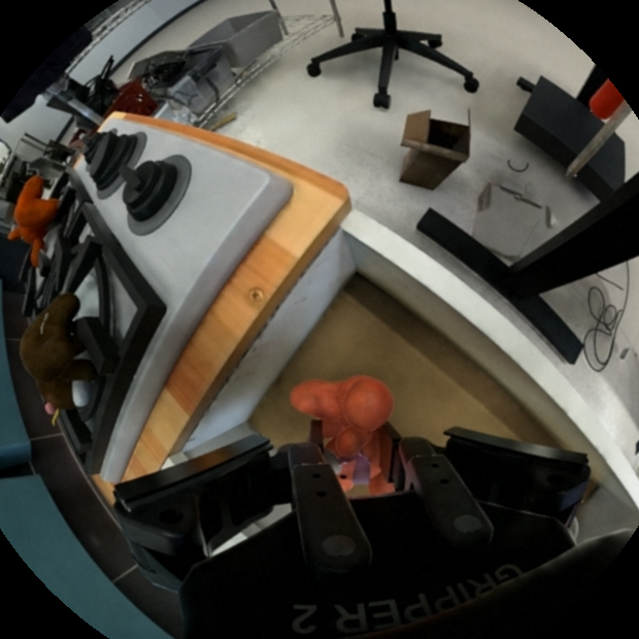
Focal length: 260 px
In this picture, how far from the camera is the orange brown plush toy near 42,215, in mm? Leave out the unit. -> 109
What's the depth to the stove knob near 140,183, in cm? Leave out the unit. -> 9.1
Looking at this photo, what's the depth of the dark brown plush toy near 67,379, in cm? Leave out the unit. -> 8.3
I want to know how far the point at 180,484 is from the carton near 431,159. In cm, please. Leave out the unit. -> 71.1
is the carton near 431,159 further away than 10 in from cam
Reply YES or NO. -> YES.
